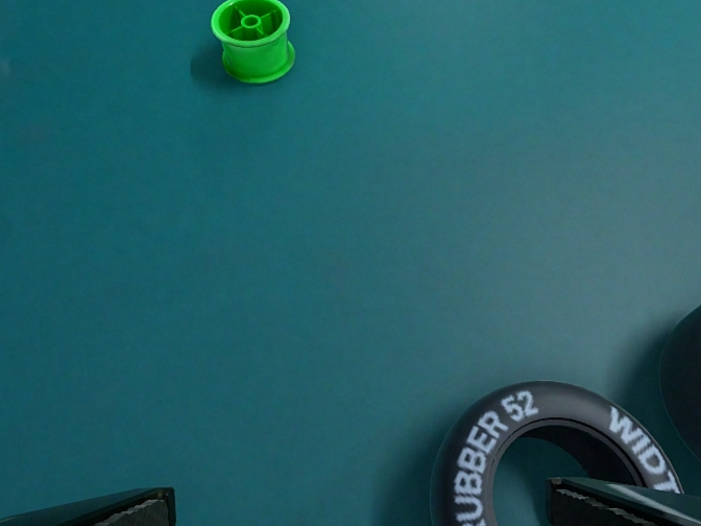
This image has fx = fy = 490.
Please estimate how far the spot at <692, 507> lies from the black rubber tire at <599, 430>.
Approximately 2.5 inches
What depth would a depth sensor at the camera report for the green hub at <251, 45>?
Approximately 6.3 inches
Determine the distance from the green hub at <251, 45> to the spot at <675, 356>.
Approximately 5.9 inches
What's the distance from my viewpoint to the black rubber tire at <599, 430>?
Approximately 3.9 inches
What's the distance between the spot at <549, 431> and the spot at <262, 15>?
Approximately 6.4 inches
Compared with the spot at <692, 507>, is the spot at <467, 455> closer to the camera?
No
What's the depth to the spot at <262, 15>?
Approximately 6.9 inches
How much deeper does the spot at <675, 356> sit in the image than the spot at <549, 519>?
Approximately 2.0 inches
